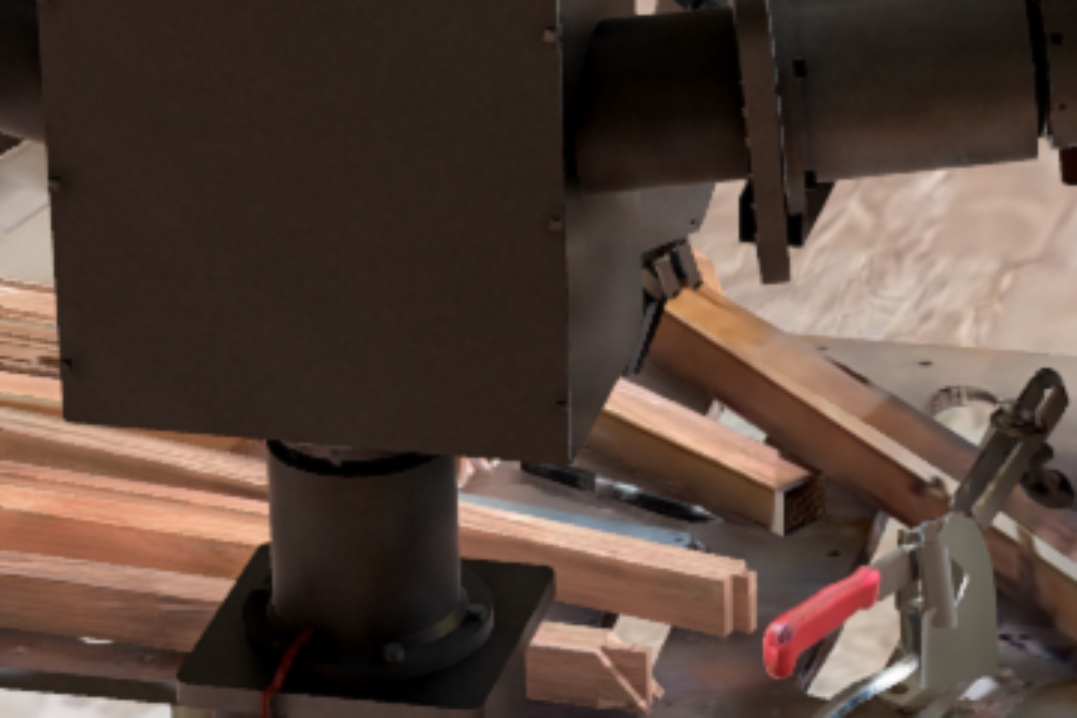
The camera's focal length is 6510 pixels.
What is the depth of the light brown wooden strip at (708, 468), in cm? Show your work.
Actual size ≈ 4.6 cm
Endpoints: (696, 496), (727, 428)
Apparent size = √((727 - 696)² + (496 - 428)²) = 75 px
Depth = focal length × actual size / apparent size = 6510 × 4.6 / 75 = 399.3 cm
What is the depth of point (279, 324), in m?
3.350
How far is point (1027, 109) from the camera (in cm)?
331.6
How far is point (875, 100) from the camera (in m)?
3.307
